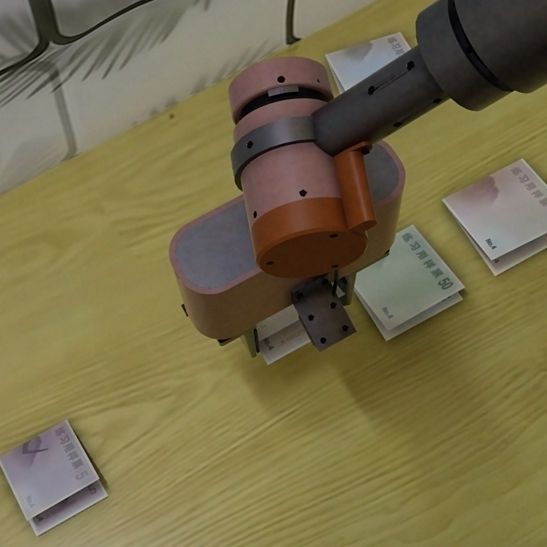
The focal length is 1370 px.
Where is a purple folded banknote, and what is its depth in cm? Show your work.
Pixel: (41, 492)
Edge pixels: (29, 439), (72, 516)
Apparent size = sqrt((72 - 29)**2 + (516 - 439)**2) = 88 px
Real size ~ 6.6 cm
Distance from the camera = focal length * real size / apparent size = 1370 * 6.6 / 88 = 102.8 cm
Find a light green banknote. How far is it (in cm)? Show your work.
Pixel: (419, 287)
Edge pixels: (365, 307), (441, 258)
Apparent size = sqrt((441 - 365)**2 + (307 - 258)**2) = 90 px
Real size ~ 6.9 cm
Distance from the camera = focal length * real size / apparent size = 1370 * 6.9 / 90 = 105.0 cm
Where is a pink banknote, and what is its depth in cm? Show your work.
Pixel: (505, 229)
Edge pixels: (485, 177), (529, 256)
Apparent size = sqrt((529 - 485)**2 + (256 - 177)**2) = 90 px
Real size ~ 7.4 cm
Distance from the camera = focal length * real size / apparent size = 1370 * 7.4 / 90 = 112.6 cm
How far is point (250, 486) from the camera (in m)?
0.99
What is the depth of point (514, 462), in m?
0.99
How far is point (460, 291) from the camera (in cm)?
104.6
